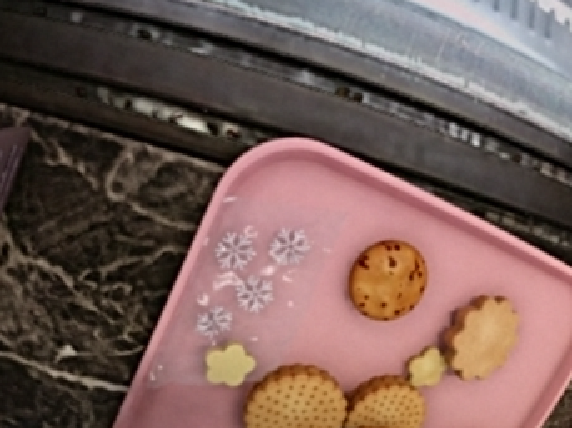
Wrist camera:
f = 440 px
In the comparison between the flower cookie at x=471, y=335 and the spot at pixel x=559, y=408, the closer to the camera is the flower cookie at x=471, y=335.
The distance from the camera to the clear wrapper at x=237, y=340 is 7.0 inches.
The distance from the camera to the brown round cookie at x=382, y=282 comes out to 7.0 inches.
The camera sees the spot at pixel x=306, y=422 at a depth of 7.3 inches.
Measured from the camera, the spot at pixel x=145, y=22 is 6.6 inches away.
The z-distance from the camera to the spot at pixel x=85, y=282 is 6.9 inches.
